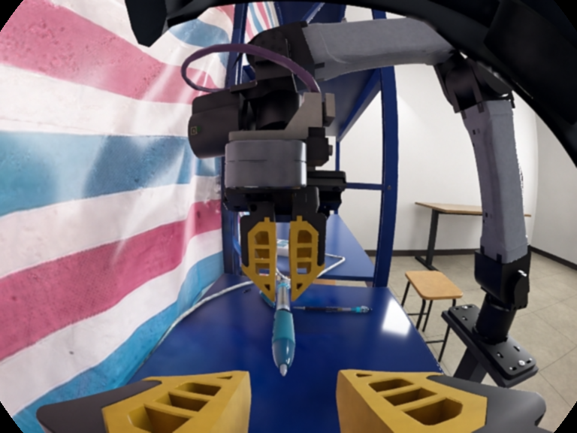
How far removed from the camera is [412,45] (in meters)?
0.186

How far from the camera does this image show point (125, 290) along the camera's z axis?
23.2 cm

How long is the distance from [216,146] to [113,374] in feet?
0.991

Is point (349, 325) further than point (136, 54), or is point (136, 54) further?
point (349, 325)

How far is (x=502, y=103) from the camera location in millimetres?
169

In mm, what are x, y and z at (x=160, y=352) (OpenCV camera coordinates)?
(-183, 194, 264)

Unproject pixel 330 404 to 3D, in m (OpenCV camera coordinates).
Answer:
(0.047, 0.208, 0.200)

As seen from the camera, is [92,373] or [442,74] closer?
[92,373]

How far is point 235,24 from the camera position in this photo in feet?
1.532

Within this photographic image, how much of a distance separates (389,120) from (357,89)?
0.976ft

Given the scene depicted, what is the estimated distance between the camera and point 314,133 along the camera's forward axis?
0.121 meters

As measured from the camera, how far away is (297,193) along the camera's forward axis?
17.2 centimetres

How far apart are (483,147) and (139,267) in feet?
1.488

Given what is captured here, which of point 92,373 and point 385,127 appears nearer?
point 92,373

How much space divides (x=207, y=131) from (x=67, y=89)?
173mm

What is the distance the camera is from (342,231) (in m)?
1.080

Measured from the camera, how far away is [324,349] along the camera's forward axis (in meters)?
0.301
